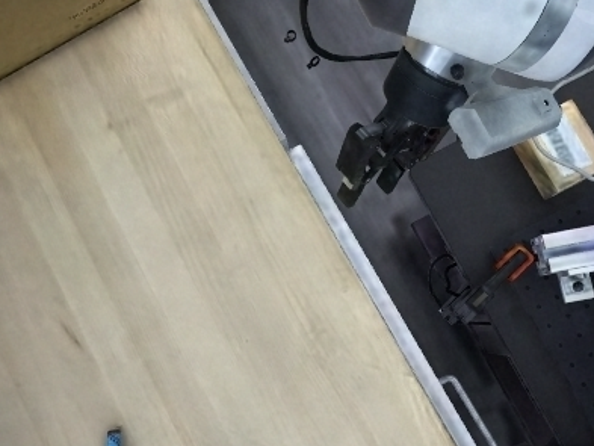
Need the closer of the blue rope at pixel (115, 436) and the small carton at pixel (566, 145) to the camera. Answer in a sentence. From the camera's viewpoint, the closer of the blue rope at pixel (115, 436) and the small carton at pixel (566, 145) is the blue rope.
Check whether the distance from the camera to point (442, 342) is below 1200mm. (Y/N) N
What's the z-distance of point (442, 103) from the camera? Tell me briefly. The camera is separated from point (442, 103) by 556mm.
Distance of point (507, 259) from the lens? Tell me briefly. In this image, the depth of point (507, 259) is roughly 756mm.
